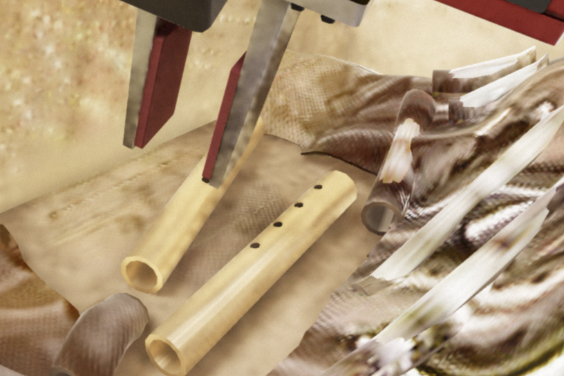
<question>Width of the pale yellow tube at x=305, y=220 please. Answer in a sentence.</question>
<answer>In reality, the pale yellow tube at x=305, y=220 is 1.5 centimeters wide.</answer>
